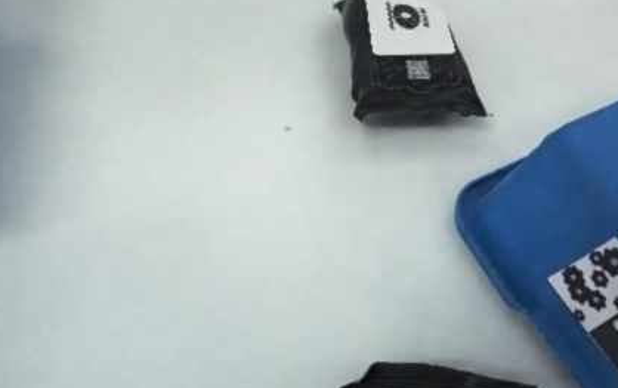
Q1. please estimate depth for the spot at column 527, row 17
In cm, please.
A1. 38.6

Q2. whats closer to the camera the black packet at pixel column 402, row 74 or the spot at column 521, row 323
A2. spot at column 521, row 323

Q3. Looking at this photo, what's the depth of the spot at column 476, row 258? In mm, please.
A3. 241

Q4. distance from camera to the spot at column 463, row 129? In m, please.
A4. 0.306

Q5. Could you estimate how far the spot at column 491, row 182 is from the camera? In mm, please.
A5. 273

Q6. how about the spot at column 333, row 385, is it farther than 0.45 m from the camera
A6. nope

